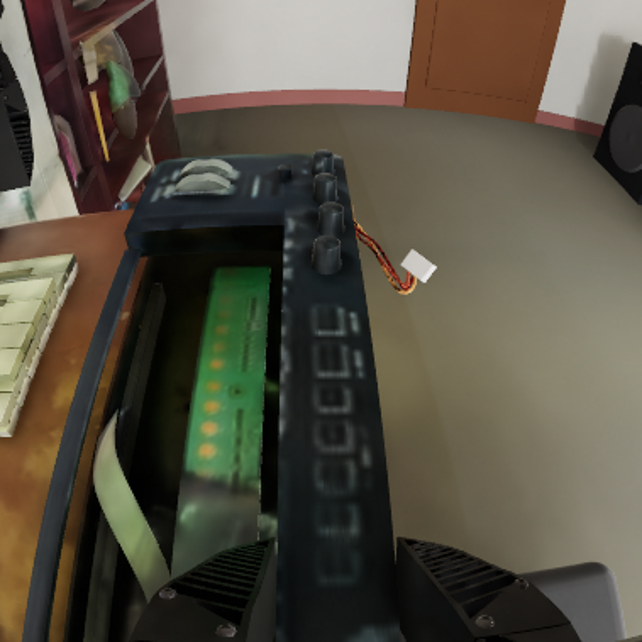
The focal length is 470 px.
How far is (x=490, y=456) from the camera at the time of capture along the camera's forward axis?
3.436 ft

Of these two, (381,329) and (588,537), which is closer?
(588,537)

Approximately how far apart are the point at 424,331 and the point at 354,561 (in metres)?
1.221

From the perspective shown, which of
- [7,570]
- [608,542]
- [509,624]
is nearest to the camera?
[509,624]

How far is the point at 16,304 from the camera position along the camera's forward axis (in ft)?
0.849

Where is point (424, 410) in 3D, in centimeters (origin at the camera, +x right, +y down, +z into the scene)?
(25.7, 21.7, 113.0)

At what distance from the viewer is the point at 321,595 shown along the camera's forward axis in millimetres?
120

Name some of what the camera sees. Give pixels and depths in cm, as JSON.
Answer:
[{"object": "long green circuit board", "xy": [229, 366], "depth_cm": 23.2}]

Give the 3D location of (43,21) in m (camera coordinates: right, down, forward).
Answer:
(-0.501, -0.607, 0.672)

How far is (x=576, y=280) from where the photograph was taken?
1.544m

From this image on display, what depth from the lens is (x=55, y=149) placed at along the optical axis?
471 millimetres

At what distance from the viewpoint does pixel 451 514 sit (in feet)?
3.097

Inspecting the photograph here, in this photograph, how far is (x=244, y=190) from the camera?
269 millimetres

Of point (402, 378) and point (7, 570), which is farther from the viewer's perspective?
point (402, 378)

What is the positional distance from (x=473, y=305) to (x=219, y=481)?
52.05 inches

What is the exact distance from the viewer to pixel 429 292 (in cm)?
143.0

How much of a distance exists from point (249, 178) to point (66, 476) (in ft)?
0.655

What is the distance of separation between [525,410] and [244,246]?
3.594ft
